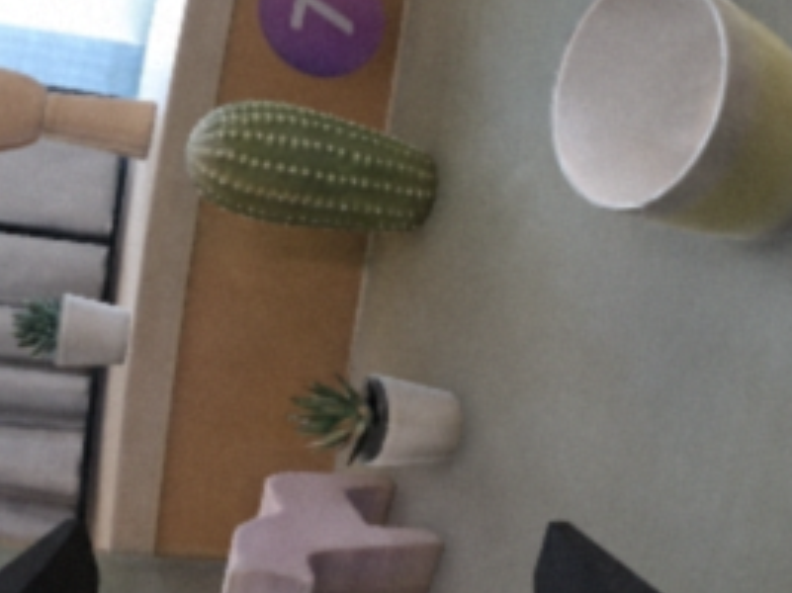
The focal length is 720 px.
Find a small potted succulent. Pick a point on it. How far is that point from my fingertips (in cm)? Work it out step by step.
Where the fingertips would meet: pixel (316, 556), depth ≈ 10.6 cm
Small potted succulent: pixel (87, 327), depth ≈ 57.6 cm
Ahead = object depth - fingertip depth = 57.6 - 10.6 = 47.0 cm
Right of the fingertips ≈ -18.2 cm
Down from the fingertips ≈ -2.0 cm
Straight-line distance = sqrt(ahead^2 + right^2 + down^2) = sqrt(47.0^2 + (-18.2)^2 + (-2.0)^2) = 50.4 cm
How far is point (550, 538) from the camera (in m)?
0.101
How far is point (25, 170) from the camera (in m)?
0.841
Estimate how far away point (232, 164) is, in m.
0.482
